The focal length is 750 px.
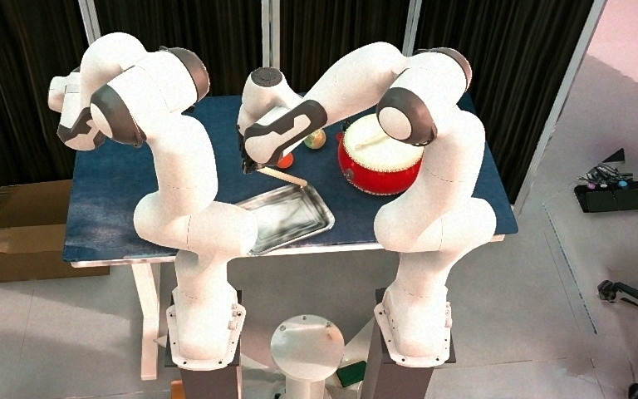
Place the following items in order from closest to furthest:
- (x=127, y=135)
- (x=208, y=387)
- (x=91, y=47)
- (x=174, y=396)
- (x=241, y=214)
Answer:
(x=127, y=135) < (x=91, y=47) < (x=241, y=214) < (x=208, y=387) < (x=174, y=396)

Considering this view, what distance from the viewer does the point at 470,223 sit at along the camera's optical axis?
5.045ft

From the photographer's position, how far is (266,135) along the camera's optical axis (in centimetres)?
156.4

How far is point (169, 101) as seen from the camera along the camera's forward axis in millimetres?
1303

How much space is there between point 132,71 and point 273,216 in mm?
787

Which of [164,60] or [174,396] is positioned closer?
[164,60]

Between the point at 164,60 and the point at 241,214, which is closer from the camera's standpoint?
the point at 164,60

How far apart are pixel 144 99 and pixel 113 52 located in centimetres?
12.2

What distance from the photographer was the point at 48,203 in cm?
269.5

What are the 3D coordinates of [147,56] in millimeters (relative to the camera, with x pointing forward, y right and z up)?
(1347, -307, 257)

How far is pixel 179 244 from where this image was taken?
1524mm

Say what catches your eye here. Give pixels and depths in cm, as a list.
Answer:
- wooden drumstick (267, 170): 193.7 cm
- office chair (606, 290): 272.1 cm
- black rectangular box (593, 199): 304.3 cm

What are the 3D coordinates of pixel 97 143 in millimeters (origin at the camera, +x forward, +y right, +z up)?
(1637, -482, 122)

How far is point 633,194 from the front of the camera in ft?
10.076

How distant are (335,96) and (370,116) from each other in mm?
676

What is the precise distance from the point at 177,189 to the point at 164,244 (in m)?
0.208

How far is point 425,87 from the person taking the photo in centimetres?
131.0

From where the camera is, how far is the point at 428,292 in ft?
5.509
